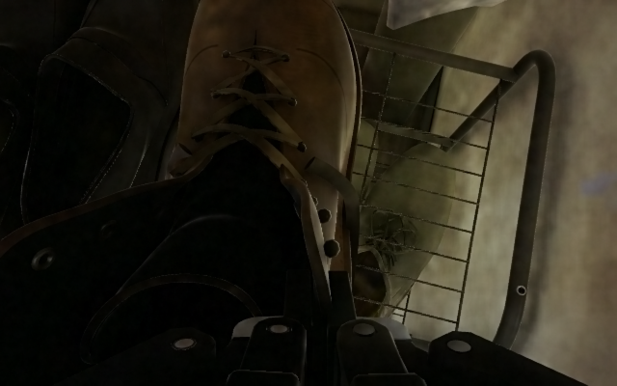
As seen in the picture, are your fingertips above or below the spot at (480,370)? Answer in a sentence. In the picture, the fingertips are above the spot at (480,370).
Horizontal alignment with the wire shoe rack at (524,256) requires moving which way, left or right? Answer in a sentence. Relative to the end effector, the wire shoe rack at (524,256) falls on the right.
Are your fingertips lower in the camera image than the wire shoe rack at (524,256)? Yes.
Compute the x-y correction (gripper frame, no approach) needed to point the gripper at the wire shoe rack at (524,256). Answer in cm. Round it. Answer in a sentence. To line the gripper up with the wire shoe rack at (524,256) in its own frame, it should move 16 cm right and 6 cm down.
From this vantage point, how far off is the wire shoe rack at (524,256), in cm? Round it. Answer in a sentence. In this image, the depth of the wire shoe rack at (524,256) is roughly 35 cm.
